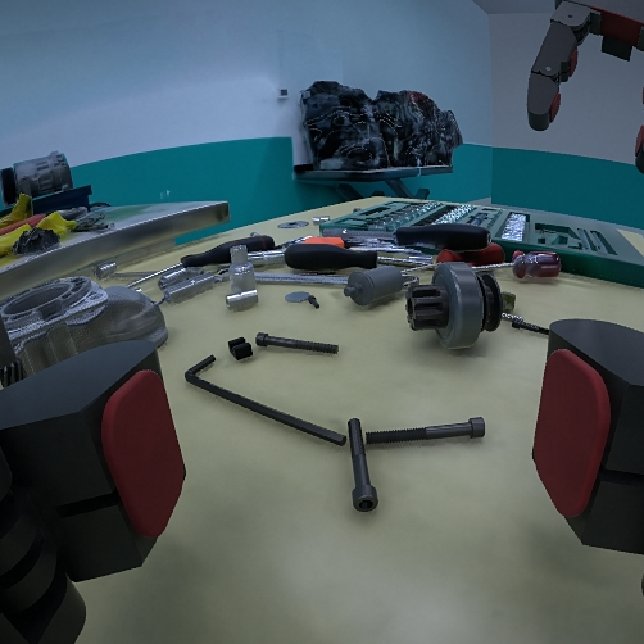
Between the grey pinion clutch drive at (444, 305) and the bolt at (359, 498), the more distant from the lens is the grey pinion clutch drive.
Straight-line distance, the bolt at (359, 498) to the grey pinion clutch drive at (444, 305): 4.7 in.
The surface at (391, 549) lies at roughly 4.1 in from the camera.
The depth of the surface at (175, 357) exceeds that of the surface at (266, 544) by 4.8 in.
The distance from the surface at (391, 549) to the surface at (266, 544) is 1.6 in.
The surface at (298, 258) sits 14.0 in from the camera.
